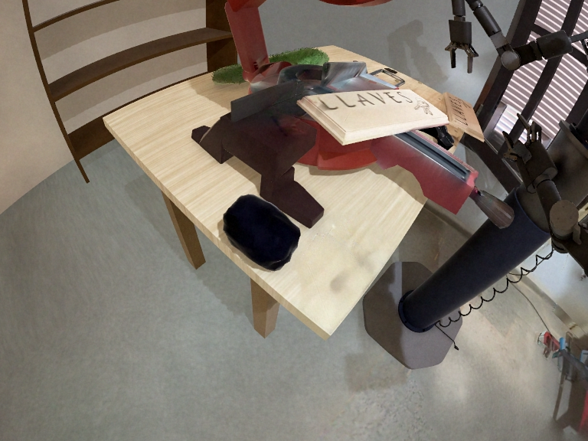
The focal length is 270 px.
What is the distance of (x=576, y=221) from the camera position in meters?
0.247

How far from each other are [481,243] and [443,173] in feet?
1.467

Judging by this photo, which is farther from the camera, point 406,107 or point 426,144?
point 406,107

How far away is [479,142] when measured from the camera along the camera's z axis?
42.59 inches

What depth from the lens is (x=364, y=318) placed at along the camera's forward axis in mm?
1081

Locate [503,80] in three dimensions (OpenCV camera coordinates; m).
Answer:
(0.953, -0.639, 0.832)

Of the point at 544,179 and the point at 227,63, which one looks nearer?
the point at 544,179

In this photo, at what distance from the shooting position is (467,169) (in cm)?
37.4

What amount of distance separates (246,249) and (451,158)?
355 millimetres

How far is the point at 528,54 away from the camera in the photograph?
0.539 m

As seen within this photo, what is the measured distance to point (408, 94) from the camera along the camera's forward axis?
0.488 meters

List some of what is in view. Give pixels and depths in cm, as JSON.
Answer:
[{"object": "red mitre saw", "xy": [276, 112], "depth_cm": 39.6}]

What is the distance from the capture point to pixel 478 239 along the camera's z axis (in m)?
0.673

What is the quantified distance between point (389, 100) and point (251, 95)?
0.260 meters

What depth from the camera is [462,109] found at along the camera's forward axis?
74.6 centimetres

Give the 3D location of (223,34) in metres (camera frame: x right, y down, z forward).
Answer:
(-0.503, -1.319, 1.535)

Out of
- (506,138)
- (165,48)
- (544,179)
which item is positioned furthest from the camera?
(165,48)

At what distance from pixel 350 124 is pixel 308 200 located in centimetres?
12.8
